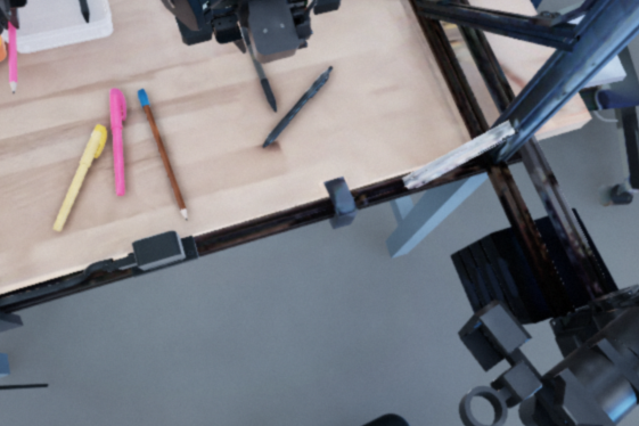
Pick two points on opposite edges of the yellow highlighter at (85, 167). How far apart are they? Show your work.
Physical size ≈ 13.5 cm
Opposite edges: (57, 231), (104, 126)
Apparent size = sqrt((104 - 57)^2 + (231 - 126)^2) = 115 px
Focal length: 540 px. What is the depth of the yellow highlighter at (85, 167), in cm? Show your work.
Depth = focal length * physical size / apparent size = 540 * 13.5 / 115 = 63.4 cm
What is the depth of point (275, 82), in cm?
70.8
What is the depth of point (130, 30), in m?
0.711
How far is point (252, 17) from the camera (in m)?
0.533
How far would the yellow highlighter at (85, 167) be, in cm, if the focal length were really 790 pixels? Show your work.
Depth = focal length * physical size / apparent size = 790 * 13.5 / 115 = 92.7 cm
